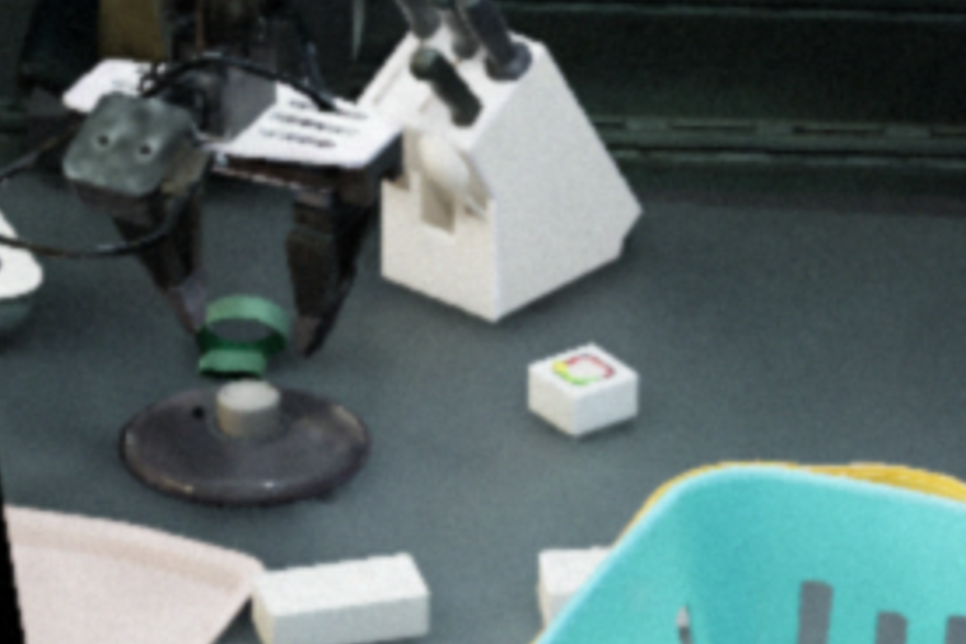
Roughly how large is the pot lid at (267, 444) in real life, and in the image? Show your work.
Physical size ≈ 11.3 cm
Opposite edges: (119, 444), (371, 444)
Apparent size = 371 − 119 = 252 px
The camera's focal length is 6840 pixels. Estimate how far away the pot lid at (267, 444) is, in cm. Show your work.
Distance = focal length × physical size ÷ apparent size = 6840 × 11.3 ÷ 252 = 306.7 cm
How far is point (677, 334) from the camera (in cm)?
320.3
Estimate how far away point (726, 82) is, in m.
3.450
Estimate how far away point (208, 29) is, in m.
2.961
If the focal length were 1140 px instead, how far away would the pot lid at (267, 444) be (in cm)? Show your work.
Distance = focal length × physical size ÷ apparent size = 1140 × 11.3 ÷ 252 = 51.1 cm
